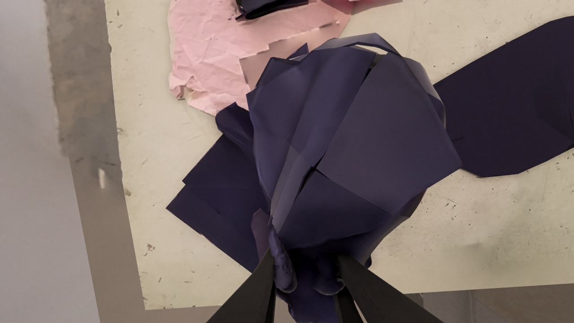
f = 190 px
Between the surface at <387, 80> and the surface at <511, 171>, the nearer to the camera turns out to be the surface at <387, 80>.
The surface at <137, 96> and the surface at <339, 301> sit about 0.233 m from each other.
As the crow flies, the surface at <189, 229> to the surface at <387, 80> is 0.202 m.
The camera is separated from the surface at <137, 96> by 0.180 m.
The estimated depth of the surface at <275, 85> from the camera is 0.107 m.
The camera sees the surface at <441, 128> at a depth of 0.072 m.
